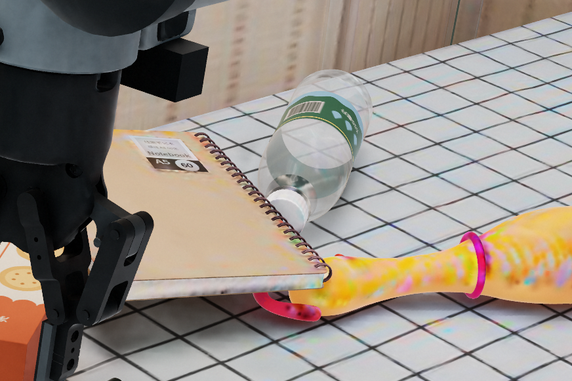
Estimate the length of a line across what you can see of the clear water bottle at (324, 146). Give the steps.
True span ≈ 6.0 cm
Edge pixels: (278, 123), (354, 161)
Span in the image = sqrt((354 - 278)^2 + (161 - 123)^2) = 85 px
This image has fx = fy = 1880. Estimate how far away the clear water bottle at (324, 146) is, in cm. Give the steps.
Depth = focal length * true span / span in the image = 1880 * 6.0 / 85 = 132.7 cm
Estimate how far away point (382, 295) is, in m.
1.21
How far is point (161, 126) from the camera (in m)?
1.46
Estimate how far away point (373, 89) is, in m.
1.57
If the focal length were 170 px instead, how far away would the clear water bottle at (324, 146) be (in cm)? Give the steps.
Depth = focal length * true span / span in the image = 170 * 6.0 / 85 = 12.0 cm
